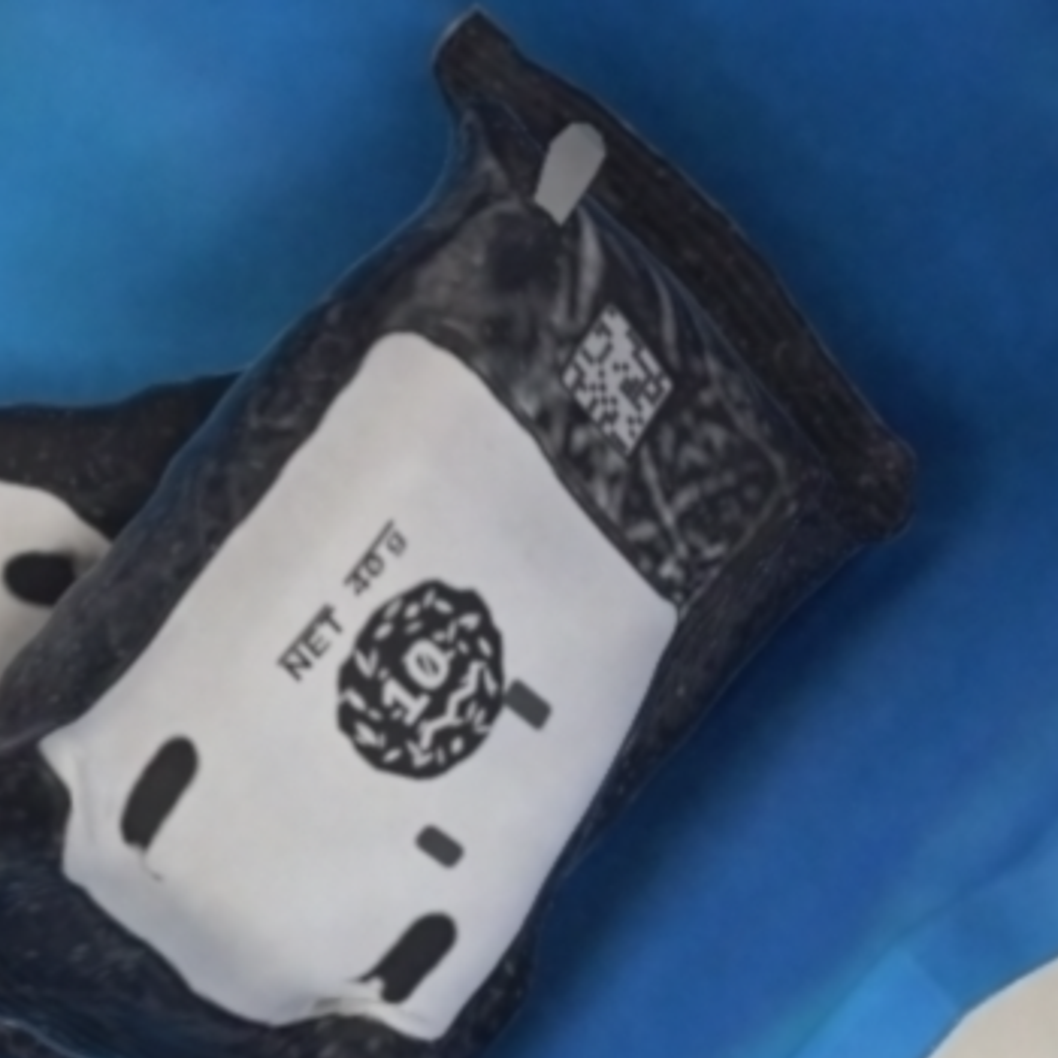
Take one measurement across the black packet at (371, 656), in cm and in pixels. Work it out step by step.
True size ≈ 12.8 cm
Opposite edges: (42, 1041), (740, 227)
Size in pixels = √((740 - 42)² + (1041 - 227)²) = 1072 px
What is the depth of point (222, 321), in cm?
23.3
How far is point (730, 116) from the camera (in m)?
0.216
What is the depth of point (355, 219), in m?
0.236
